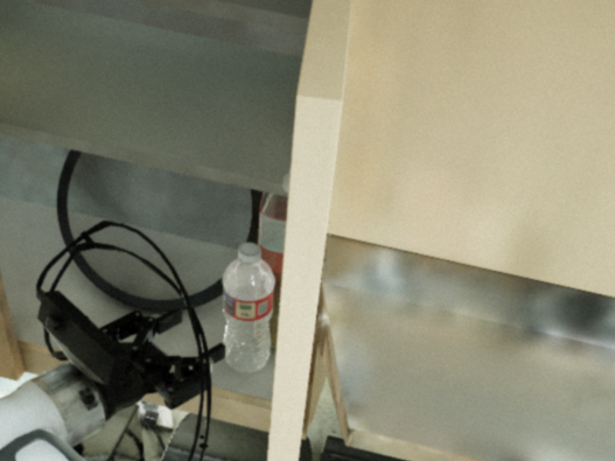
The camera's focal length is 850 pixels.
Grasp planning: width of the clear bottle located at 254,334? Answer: Roughly 6.1cm.
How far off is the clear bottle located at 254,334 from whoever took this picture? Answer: The camera is 110.2cm from the clear bottle located at 254,334.
